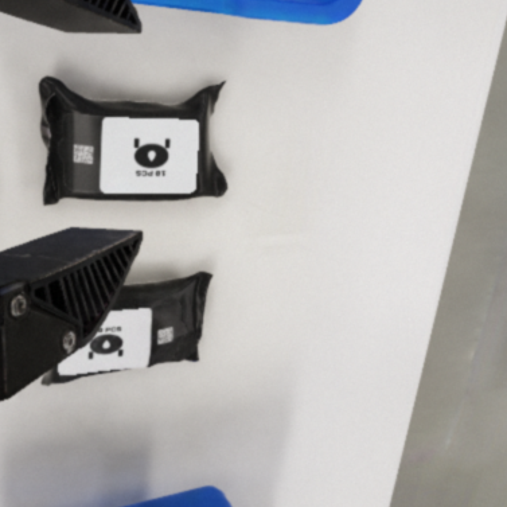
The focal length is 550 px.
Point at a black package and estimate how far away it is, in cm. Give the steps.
Location: (109, 153)
Edge pixels: (41, 140), (209, 138)
Span in the image = √((209 − 41)² + (140 − 138)²) = 168 px
True span ≈ 10.7 cm
Distance = focal length × true span / span in the image = 550 × 10.7 / 168 = 35.0 cm
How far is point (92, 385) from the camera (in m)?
0.456
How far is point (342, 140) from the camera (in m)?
0.464
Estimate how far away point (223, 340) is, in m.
0.492
